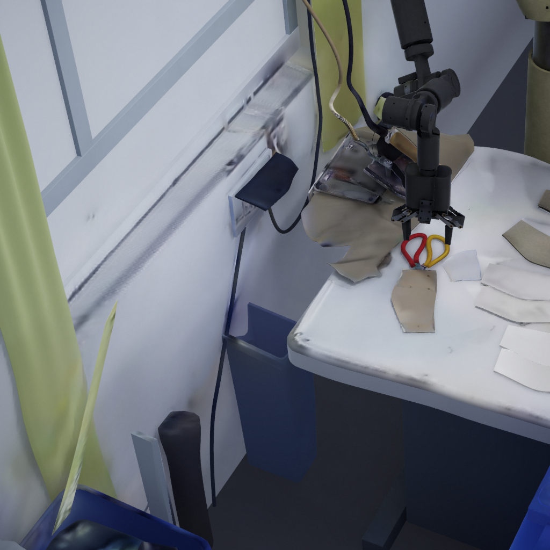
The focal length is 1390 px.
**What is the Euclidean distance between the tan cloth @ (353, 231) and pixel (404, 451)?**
Roughly 1.8 feet.

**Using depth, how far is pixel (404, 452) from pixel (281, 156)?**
Roughly 2.5 feet.

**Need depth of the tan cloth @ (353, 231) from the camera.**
Roughly 10.6 feet.

